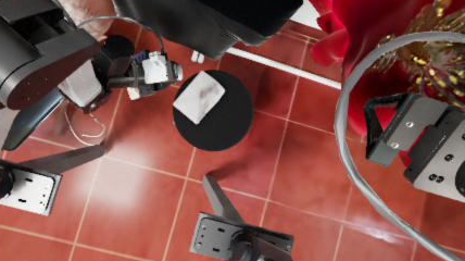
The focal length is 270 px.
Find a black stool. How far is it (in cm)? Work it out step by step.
Position in the image: (220, 136)
Endpoints: (189, 143), (243, 83)
Size in pixels = √((243 - 189)² + (143 - 83)²) = 81 px
Actual size ≈ 24.6 cm
Depth = focal length · actual size / size in pixels = 270 · 24.6 / 81 = 82.0 cm
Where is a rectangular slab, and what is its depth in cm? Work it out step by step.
Position in the image: (196, 91)
Endpoints: (184, 114), (215, 79)
Size in pixels = √((215 - 184)² + (114 - 79)²) = 47 px
Actual size ≈ 13.8 cm
Depth = focal length · actual size / size in pixels = 270 · 13.8 / 47 = 79.3 cm
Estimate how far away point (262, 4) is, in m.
0.472
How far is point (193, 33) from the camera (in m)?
0.670
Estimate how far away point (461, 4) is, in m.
0.296
